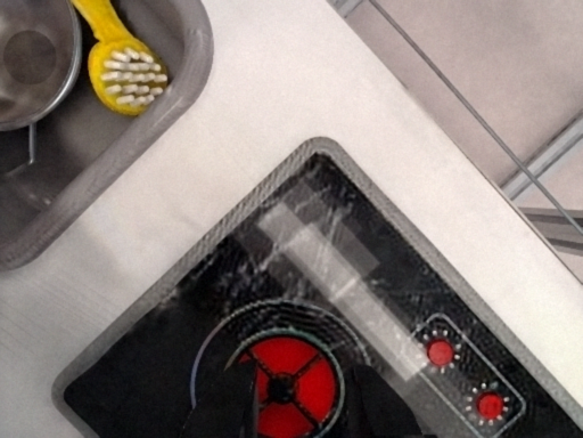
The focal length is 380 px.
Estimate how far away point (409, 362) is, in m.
0.186
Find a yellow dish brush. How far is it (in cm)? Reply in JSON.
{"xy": [132, 80], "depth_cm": 21.4}
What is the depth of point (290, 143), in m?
0.184
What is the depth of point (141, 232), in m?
0.187
